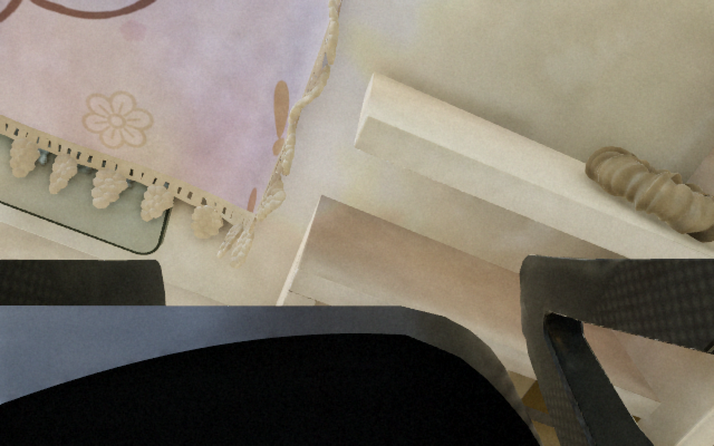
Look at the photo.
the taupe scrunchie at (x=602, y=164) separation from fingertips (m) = 0.21
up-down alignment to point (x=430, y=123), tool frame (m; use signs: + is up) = 0.02
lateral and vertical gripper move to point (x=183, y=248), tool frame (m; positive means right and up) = -0.13, -0.09
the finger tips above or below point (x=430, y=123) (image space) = below
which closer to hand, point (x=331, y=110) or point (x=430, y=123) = point (x=430, y=123)
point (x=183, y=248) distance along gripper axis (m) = 0.25
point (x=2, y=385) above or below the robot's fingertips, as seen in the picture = below
